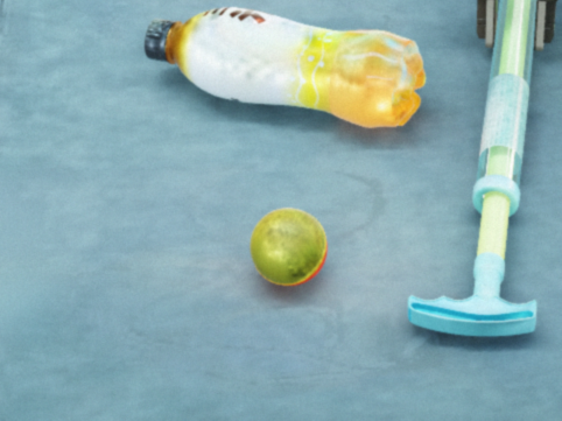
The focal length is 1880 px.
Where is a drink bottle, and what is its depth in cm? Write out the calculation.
Position in the image: (271, 63)
Edges: (166, 36), (419, 87)
Apparent size = √((419 − 166)² + (87 − 36)²) = 258 px
Physical size ≈ 18.9 cm
Depth = focal length × physical size ÷ apparent size = 1880 × 18.9 ÷ 258 = 137.7 cm
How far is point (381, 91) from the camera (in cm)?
128.0
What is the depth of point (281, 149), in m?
1.307
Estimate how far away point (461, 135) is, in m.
1.301
